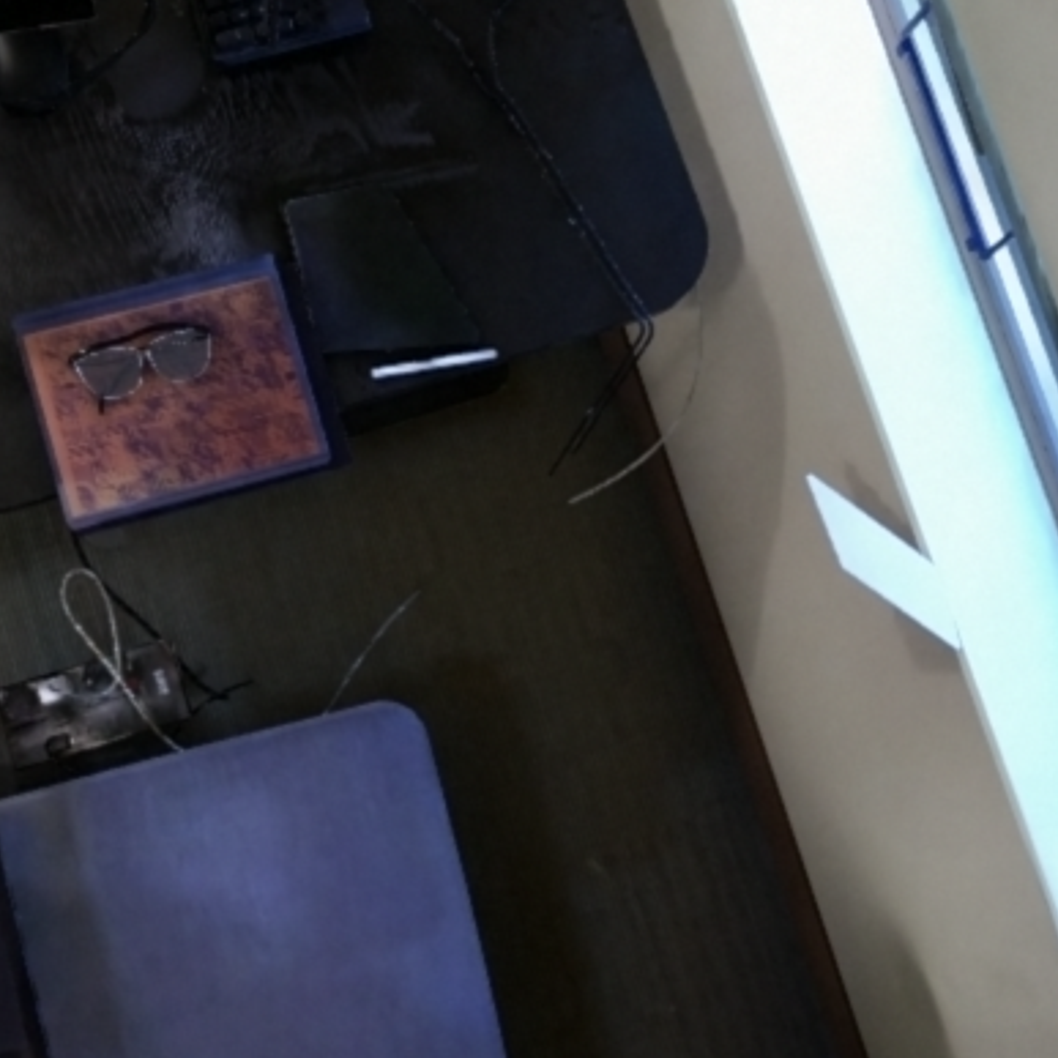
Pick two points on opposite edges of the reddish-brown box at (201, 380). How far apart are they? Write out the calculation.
Actual size ≈ 23.7 cm
Endpoints: (41, 423), (300, 355)
Size in the image = √((300 − 41)² + (423 − 355)²) = 268 px
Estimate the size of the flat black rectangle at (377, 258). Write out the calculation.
Actual size ≈ 16.3 cm
Endpoints: (360, 186), (400, 349)
Size in the image = √((400 − 360)² + (349 − 186)²) = 168 px
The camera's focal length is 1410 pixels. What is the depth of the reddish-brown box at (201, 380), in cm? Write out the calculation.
Depth = focal length × actual size ÷ size in the image = 1410 × 23.7 ÷ 268 = 124.7 cm
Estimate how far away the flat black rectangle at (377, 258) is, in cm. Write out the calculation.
Depth = focal length × actual size ÷ size in the image = 1410 × 16.3 ÷ 168 = 136.8 cm
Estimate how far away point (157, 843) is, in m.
1.544
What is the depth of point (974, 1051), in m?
1.574
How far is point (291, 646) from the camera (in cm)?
202.1
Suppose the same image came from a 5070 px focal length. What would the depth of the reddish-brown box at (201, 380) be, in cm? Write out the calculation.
Depth = focal length × actual size ÷ size in the image = 5070 × 23.7 ÷ 268 = 448.4 cm
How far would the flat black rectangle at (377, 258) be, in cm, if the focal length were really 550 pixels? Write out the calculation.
Depth = focal length × actual size ÷ size in the image = 550 × 16.3 ÷ 168 = 53.4 cm
